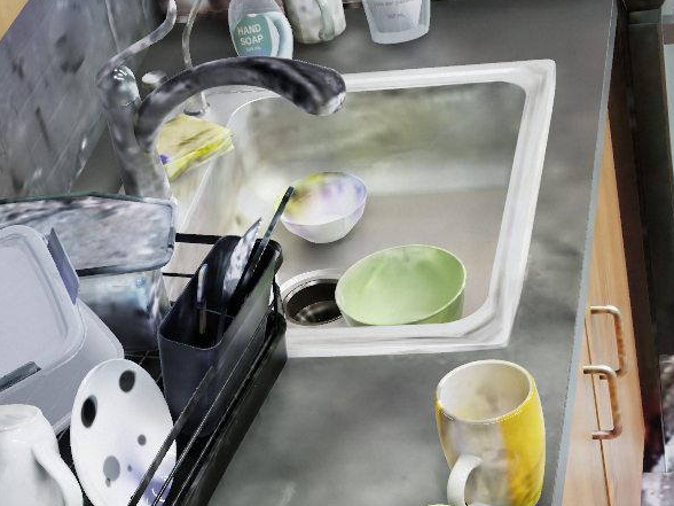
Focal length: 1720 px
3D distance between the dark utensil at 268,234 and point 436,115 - 0.65 meters
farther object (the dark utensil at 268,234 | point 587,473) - point 587,473
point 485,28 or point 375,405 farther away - point 485,28
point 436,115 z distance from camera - 2.10 meters
